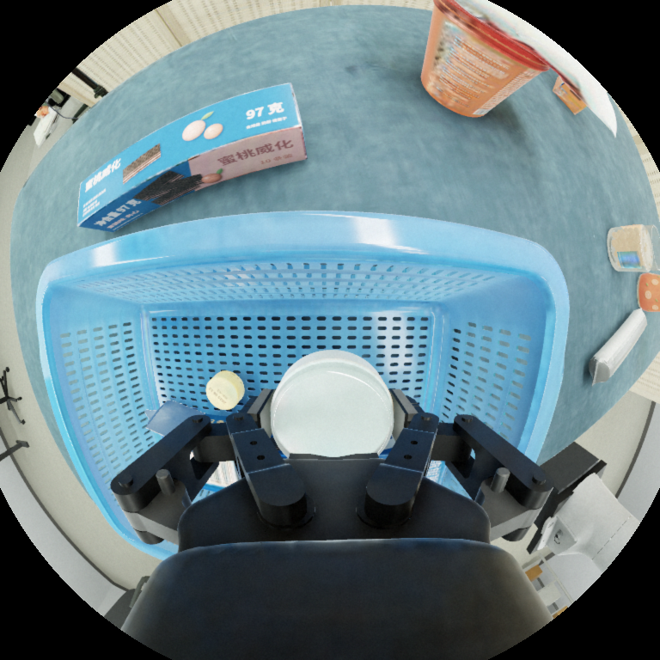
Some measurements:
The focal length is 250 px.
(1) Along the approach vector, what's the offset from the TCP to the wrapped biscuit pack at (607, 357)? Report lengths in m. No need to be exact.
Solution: About 0.03 meters.
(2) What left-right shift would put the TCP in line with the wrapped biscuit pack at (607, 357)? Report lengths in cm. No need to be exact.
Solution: 36 centimeters to the right.
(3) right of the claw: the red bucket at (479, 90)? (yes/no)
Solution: Yes.
